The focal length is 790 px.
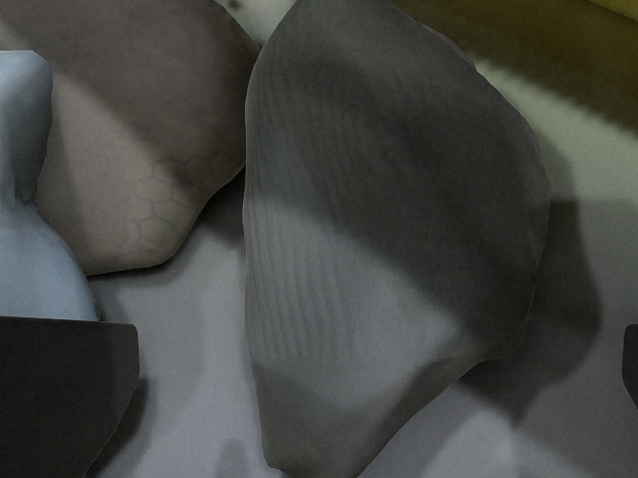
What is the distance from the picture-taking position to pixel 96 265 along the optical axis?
20.4 centimetres

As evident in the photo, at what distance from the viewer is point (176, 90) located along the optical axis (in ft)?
0.627

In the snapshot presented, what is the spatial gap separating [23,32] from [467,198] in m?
0.107

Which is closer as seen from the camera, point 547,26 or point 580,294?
point 580,294

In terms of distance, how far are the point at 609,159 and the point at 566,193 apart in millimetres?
16

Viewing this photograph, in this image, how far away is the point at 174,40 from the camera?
0.193 meters

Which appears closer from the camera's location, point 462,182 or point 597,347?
point 462,182

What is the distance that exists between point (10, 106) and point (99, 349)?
6.6cm

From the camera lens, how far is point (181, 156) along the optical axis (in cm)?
19.5

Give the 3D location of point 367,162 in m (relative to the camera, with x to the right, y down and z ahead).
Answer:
(0.009, -0.015, 0.151)

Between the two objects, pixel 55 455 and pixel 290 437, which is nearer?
pixel 55 455

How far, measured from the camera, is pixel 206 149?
19.7 cm

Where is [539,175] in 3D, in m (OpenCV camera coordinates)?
(0.053, -0.015, 0.188)

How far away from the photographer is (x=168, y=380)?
0.659 feet

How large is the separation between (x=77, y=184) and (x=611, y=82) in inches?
5.77

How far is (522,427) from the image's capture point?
0.184 metres

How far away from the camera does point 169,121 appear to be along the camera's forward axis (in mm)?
191

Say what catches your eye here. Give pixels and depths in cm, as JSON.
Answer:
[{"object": "grey ribbed cloth", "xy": [407, 289], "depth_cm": 15.4}]
